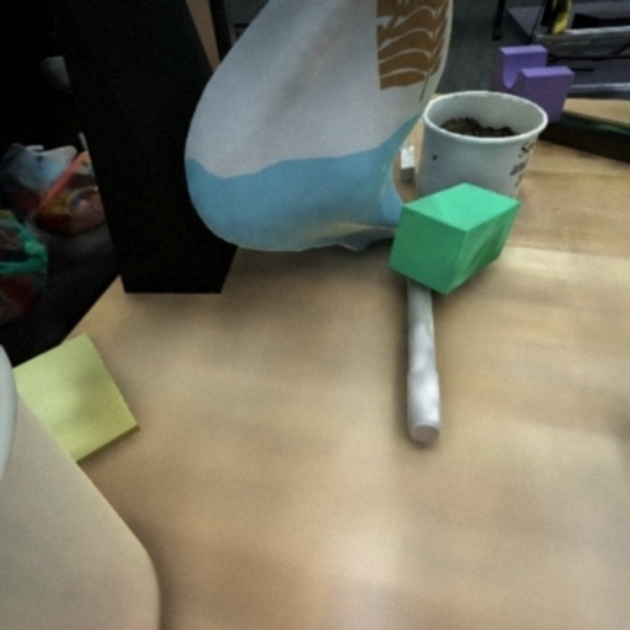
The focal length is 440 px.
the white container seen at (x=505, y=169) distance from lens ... 28.6 cm
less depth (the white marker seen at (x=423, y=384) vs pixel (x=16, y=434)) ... pixel (x=16, y=434)
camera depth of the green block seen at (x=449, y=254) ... 21.8 cm
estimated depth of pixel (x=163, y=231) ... 23.8 cm
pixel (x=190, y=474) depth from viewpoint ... 18.9 cm
